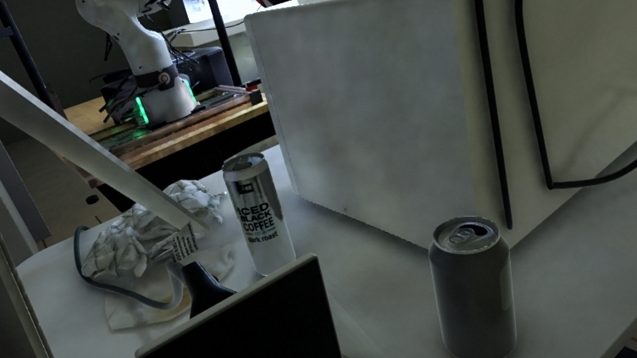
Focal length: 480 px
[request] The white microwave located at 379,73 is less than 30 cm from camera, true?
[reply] no
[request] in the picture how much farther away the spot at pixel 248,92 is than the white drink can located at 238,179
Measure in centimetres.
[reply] 89.8
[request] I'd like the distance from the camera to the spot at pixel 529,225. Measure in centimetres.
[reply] 55.4
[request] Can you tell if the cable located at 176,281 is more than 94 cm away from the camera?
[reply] no
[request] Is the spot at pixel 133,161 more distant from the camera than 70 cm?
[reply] yes
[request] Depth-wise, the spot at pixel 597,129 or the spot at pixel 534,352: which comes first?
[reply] spot at pixel 534,352
